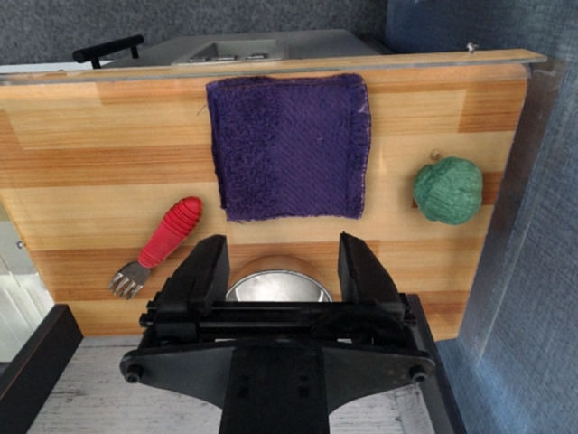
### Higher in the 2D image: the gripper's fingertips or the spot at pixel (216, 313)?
The gripper's fingertips

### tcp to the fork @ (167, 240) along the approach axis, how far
104mm

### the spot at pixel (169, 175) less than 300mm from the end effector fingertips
Yes

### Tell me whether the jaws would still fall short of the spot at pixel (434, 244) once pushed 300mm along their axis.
No

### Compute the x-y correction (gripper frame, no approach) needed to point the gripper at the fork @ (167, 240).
95mm left, 58mm down

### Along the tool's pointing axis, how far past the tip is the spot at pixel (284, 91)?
107mm

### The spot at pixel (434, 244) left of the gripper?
No

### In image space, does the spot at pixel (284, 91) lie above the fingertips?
Yes

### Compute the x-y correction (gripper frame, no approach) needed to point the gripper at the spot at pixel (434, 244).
130mm right, 71mm down

